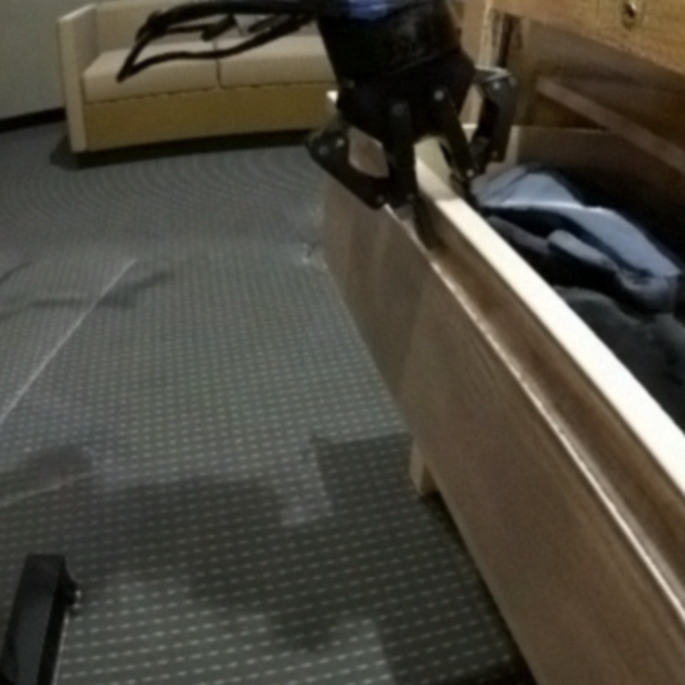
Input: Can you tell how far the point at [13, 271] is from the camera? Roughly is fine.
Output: 1.9 m
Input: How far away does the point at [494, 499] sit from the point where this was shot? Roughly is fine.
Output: 0.4 m
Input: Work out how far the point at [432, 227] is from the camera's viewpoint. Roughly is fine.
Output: 0.4 m
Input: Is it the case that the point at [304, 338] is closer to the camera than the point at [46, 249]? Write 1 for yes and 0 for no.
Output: 1
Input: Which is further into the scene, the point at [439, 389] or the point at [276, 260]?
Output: The point at [276, 260]
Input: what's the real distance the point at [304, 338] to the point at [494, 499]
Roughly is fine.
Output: 1.2 m
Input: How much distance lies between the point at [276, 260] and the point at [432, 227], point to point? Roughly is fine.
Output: 1.5 m
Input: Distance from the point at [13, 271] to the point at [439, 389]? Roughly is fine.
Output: 1.9 m
